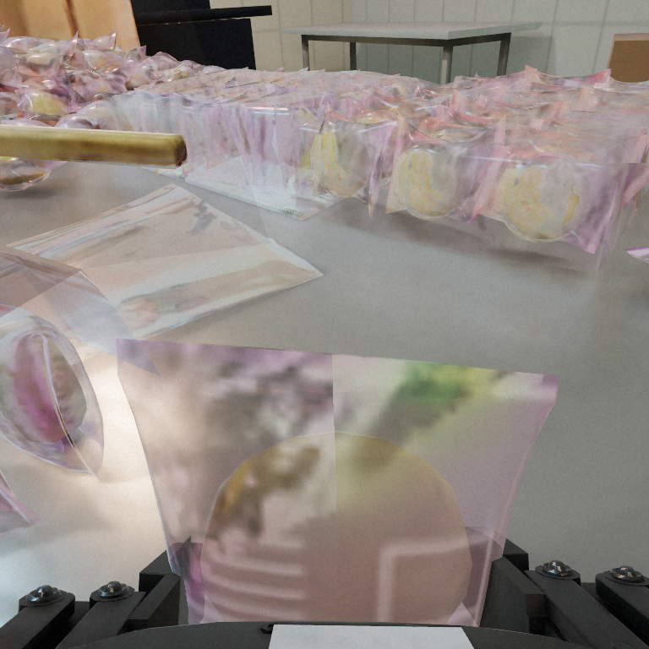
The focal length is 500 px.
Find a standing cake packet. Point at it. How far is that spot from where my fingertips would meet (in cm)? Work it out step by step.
Where the fingertips would meet: pixel (332, 571), depth ≈ 10.6 cm
Standing cake packet: pixel (37, 357), depth ≈ 17.0 cm
Forward = object depth − fingertip depth = 17.0 − 10.6 = 6.4 cm
Right of the fingertips ≈ -10.0 cm
Down from the fingertips ≈ -4.1 cm
Straight-line distance = √(forward² + right² + down²) = √(6.4² + (-10.0)² + (-4.1)²) = 12.6 cm
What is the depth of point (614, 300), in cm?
29.6
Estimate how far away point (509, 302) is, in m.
0.300
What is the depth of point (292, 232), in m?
0.408
